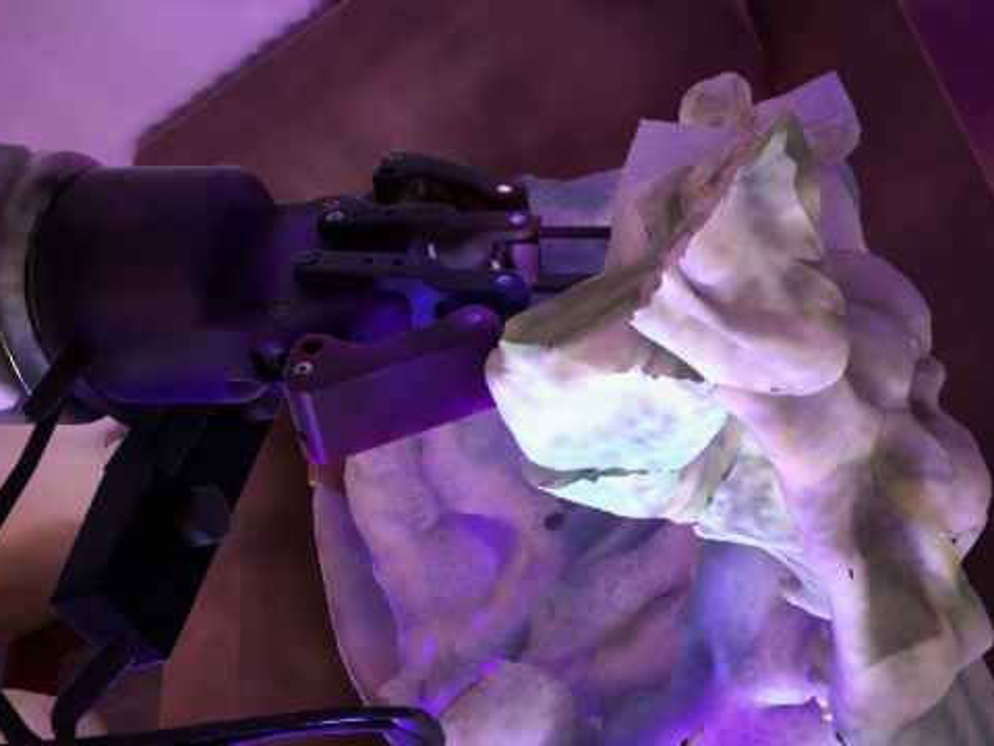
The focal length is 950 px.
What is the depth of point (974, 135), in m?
1.074
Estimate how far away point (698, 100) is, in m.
0.339
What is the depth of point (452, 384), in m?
0.256
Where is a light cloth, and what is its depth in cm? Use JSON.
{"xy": [779, 332], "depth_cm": 19.6}
